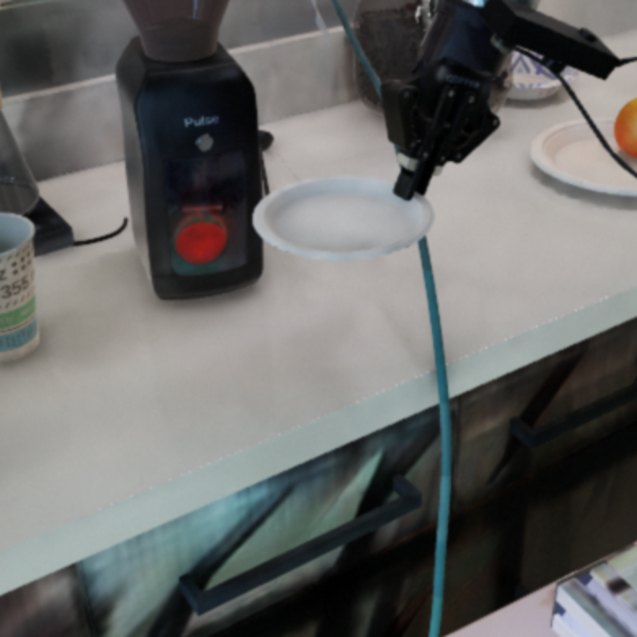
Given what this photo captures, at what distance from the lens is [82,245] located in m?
1.12

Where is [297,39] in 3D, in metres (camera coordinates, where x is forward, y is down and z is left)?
(1.371, -0.368, 0.028)

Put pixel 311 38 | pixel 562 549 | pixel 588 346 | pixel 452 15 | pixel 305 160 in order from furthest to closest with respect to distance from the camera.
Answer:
pixel 311 38 → pixel 305 160 → pixel 562 549 → pixel 588 346 → pixel 452 15

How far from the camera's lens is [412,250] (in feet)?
3.59

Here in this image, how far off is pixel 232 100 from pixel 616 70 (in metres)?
0.83

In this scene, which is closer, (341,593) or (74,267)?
(341,593)

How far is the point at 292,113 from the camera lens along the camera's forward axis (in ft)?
4.66

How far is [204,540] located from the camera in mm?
856

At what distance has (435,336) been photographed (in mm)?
909

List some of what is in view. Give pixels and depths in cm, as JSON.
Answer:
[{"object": "small white plate", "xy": [347, 207], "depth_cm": 93.7}, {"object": "power cable", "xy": [437, 595], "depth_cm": 94.1}, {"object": "coffee grinder", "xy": [207, 136], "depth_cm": 92.9}]

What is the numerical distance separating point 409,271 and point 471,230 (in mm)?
113

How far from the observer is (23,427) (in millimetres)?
857

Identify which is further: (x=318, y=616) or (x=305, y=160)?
(x=305, y=160)

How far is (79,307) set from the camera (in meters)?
1.01

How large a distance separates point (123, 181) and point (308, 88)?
31.1 cm

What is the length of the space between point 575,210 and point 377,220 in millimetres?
344

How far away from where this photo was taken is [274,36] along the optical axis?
1371 millimetres

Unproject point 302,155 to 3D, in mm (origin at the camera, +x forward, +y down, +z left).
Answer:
(1309, -205, 20)
